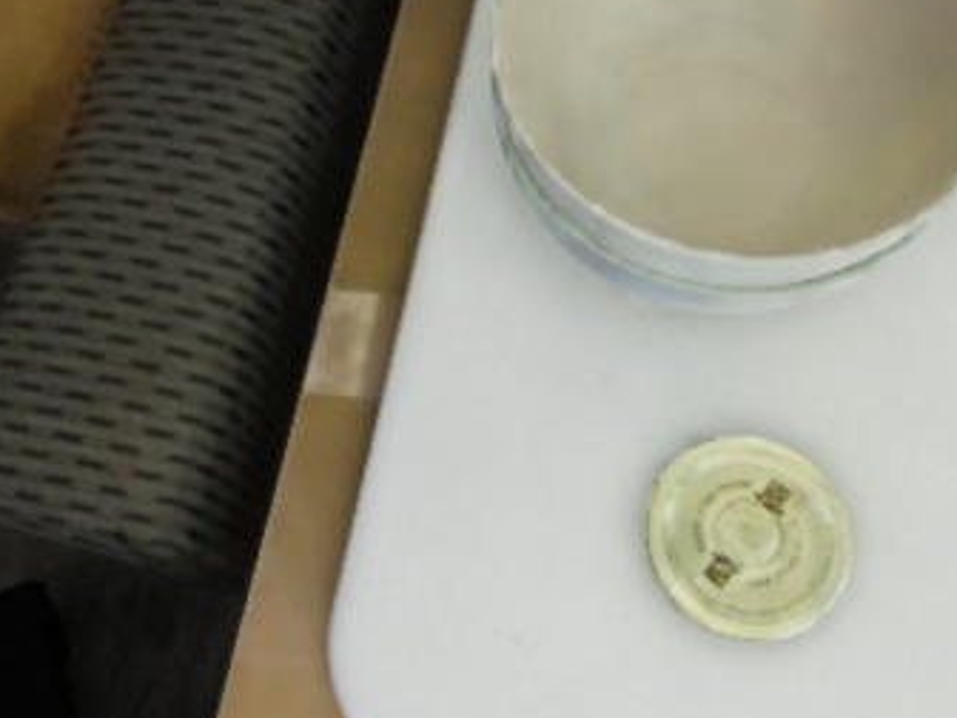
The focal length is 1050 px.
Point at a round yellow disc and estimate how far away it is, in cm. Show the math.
Position in the image: (727, 559)
Edges: (675, 612), (819, 467)
Span in the image = sqrt((819 - 675)**2 + (612 - 467)**2) = 204 px
Real span ~ 6.7 cm
Depth = focal length * real span / span in the image = 1050 * 6.7 / 204 = 34.5 cm
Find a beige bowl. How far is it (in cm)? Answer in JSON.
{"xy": [781, 112], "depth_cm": 36.8}
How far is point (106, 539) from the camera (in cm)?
43.1
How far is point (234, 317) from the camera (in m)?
0.462
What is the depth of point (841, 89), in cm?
36.1
